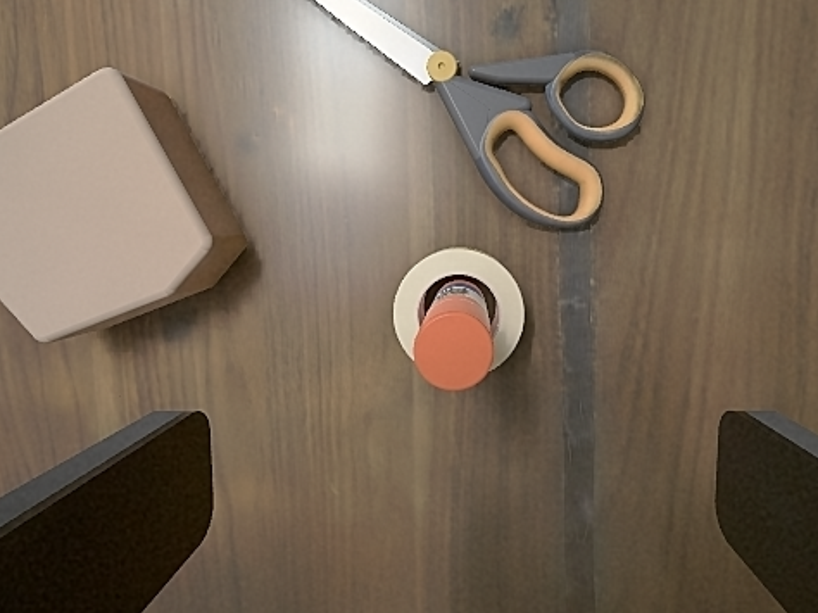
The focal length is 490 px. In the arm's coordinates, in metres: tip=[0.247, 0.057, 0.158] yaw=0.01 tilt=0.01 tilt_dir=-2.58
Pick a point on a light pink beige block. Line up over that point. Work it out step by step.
Light pink beige block: pixel (107, 163)
Where the gripper would land: (467, 353)
Error right in the picture ~ -0.160 m
Error up in the picture ~ 0.070 m
Picture right, in the arm's axes = (cos(yaw), sin(yaw)) = (cos(0.01), sin(0.01)) = (1.000, 0.010)
Picture up, in the arm's axes = (-sin(yaw), cos(yaw)) = (-0.010, 1.000)
Move = error right * picture right + error up * picture up = -0.160 * (1.000, 0.010) + 0.070 * (-0.010, 1.000) = (-0.161, 0.068) m
New position = tip + move = (0.247, 0.057) + (-0.161, 0.068) = (0.086, 0.125) m
Length of the move = sqrt((-0.161)**2 + 0.068**2) = 0.175 m
Lined up before moving (within 0.02 m)? 0.175 >= 0.02, so no
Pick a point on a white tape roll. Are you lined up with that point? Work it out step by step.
White tape roll: pixel (446, 263)
Where the gripper would land: (467, 353)
Error right in the picture ~ -0.011 m
Error up in the picture ~ 0.025 m
Picture right, in the arm's axes = (cos(yaw), sin(yaw)) = (cos(0.01), sin(0.01)) = (1.000, 0.010)
Picture up, in the arm's axes = (-sin(yaw), cos(yaw)) = (-0.010, 1.000)
Move = error right * picture right + error up * picture up = -0.011 * (1.000, 0.010) + 0.025 * (-0.010, 1.000) = (-0.011, 0.025) m
New position = tip + move = (0.247, 0.057) + (-0.011, 0.025) = (0.236, 0.082) m
Length of the move = sqrt((-0.011)**2 + 0.025**2) = 0.027 m
Lined up (within 0.02 m)? 0.027 >= 0.02, so no
